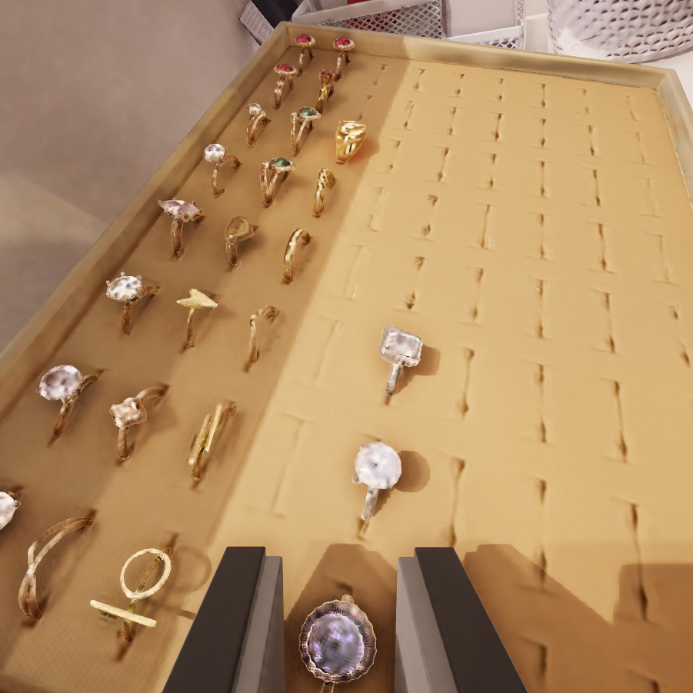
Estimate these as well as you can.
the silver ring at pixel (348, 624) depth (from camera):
8 cm.
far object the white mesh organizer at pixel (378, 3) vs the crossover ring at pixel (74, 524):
The white mesh organizer.
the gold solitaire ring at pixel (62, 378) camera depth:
11 cm.
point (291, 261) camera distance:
14 cm.
